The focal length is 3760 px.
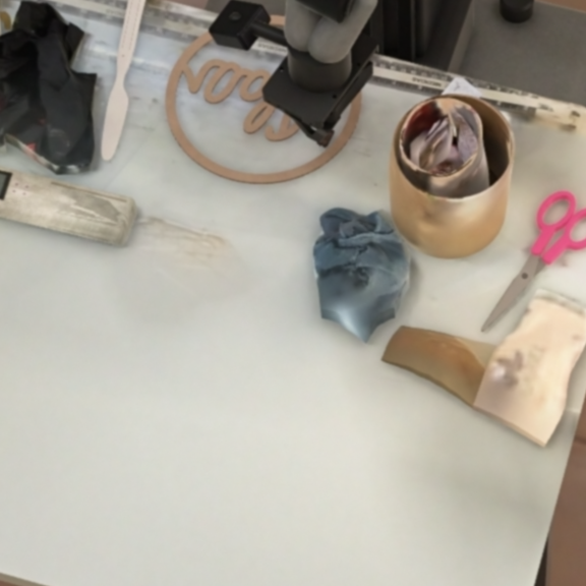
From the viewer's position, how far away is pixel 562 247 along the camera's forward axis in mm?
3450

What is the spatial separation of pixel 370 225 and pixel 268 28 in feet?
0.677

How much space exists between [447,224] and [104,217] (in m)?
0.321

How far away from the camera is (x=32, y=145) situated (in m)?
3.517

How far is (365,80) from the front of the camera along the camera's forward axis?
3.431 m

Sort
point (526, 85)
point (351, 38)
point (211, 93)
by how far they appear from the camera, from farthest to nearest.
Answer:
point (526, 85) > point (211, 93) > point (351, 38)

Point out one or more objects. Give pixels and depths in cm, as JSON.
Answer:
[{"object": "crumpled blue cloth", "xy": [363, 286], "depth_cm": 341.4}, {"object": "cream rectangular slab", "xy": [516, 369], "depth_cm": 338.1}, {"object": "brown curved strip", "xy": [410, 350], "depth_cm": 340.3}, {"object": "black cloth", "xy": [7, 84], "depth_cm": 353.4}]

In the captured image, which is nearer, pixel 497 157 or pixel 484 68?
pixel 497 157

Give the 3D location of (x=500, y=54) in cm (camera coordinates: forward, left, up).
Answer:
(431.8, -23.7, 27.4)

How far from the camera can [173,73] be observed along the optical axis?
3.564 meters

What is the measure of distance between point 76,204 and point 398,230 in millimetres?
298

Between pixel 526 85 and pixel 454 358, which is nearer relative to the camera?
pixel 454 358

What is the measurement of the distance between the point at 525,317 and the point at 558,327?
3.2 centimetres

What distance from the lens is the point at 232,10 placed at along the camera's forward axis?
343.4cm

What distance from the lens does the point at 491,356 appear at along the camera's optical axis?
3.393 metres

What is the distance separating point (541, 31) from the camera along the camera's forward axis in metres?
4.331

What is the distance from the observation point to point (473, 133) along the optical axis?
3.400 m

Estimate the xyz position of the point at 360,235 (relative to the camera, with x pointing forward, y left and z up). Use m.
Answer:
(3.435, -0.062, 0.053)
